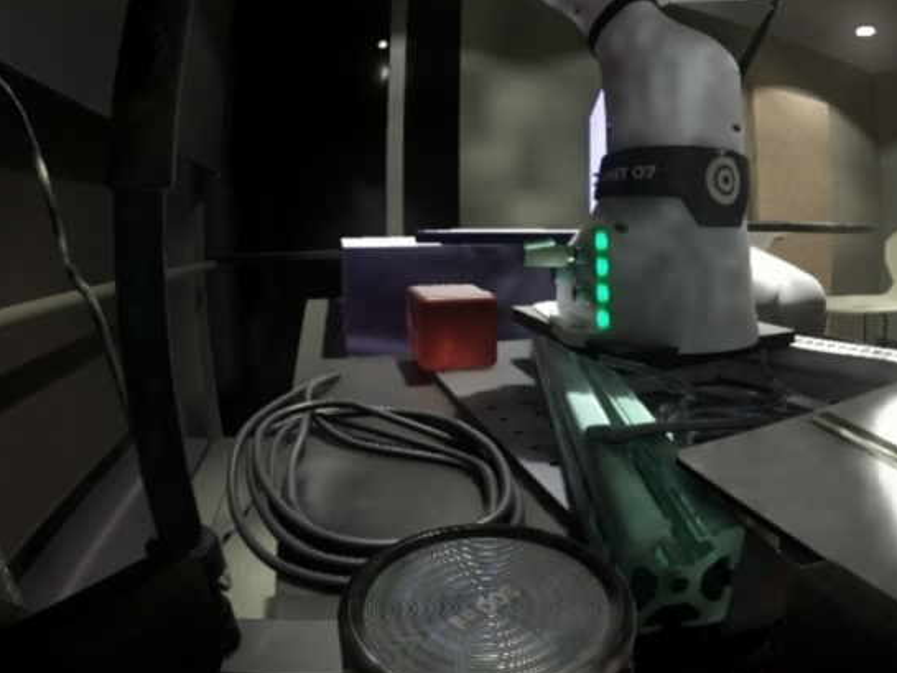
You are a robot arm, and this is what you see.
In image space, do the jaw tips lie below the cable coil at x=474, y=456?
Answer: Yes.
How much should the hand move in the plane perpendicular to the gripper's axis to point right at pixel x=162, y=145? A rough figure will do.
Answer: The move is 3 in left and 4 in up.
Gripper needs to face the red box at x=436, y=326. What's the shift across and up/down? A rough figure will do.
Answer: The offset is 3 in left and 2 in up.
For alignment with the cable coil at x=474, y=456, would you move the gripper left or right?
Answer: From what I can see, left.
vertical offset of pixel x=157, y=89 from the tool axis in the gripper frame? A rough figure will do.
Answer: Go 4 in up.
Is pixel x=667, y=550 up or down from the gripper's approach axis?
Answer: For pointing at pixel x=667, y=550, the required vertical shift in gripper coordinates is down.
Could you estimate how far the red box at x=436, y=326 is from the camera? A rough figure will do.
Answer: About 18 in from the camera.
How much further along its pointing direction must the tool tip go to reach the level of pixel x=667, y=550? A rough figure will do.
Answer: 3 in along the approach axis.
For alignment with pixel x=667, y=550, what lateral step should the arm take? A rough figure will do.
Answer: 2 in right to line up with pixel x=667, y=550.
